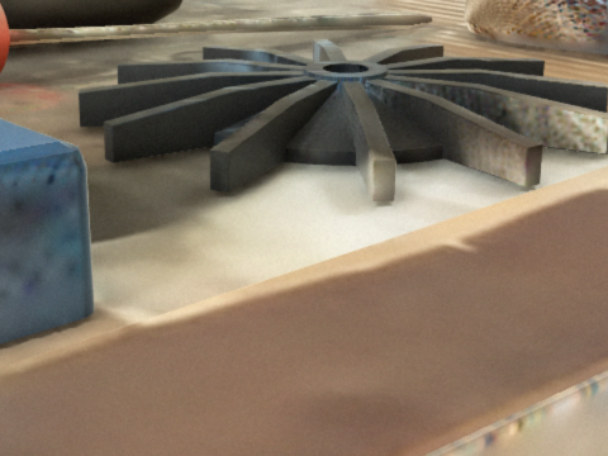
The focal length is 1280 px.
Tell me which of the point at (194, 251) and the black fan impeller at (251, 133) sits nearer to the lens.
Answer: point at (194, 251)
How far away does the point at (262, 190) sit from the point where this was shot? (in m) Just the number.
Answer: 0.207
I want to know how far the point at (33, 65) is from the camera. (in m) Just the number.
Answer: 0.300
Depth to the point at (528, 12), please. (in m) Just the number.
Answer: 0.321
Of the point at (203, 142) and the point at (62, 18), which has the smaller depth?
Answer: point at (203, 142)
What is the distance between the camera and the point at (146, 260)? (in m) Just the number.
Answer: 0.176
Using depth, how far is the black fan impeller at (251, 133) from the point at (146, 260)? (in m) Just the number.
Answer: 0.040
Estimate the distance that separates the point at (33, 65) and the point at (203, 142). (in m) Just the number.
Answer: 0.088
